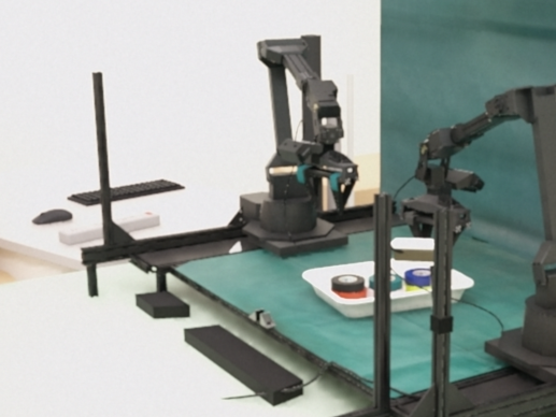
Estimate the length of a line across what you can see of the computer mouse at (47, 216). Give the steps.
Real size: about 11.8 cm
Edges: (31, 219), (73, 213)
Apparent size = sqrt((73 - 31)^2 + (219 - 213)^2) = 42 px
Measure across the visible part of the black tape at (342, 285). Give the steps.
Real size: about 7.0 cm
Edges: (330, 283), (365, 283)
Apparent size = 365 - 330 = 35 px
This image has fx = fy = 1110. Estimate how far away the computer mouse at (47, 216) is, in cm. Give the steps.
Distance from the camera = focal length * real size / apparent size = 1110 * 11.8 / 42 = 311.9 cm
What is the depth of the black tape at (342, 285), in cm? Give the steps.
Distance from the camera = focal length * real size / apparent size = 1110 * 7.0 / 35 = 222.0 cm
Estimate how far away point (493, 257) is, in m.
2.514
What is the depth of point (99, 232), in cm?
300.9
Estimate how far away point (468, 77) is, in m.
2.586
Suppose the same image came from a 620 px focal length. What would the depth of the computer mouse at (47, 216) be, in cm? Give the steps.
Distance from the camera = focal length * real size / apparent size = 620 * 11.8 / 42 = 174.2 cm
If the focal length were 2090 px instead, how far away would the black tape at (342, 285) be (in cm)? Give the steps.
Distance from the camera = focal length * real size / apparent size = 2090 * 7.0 / 35 = 418.0 cm
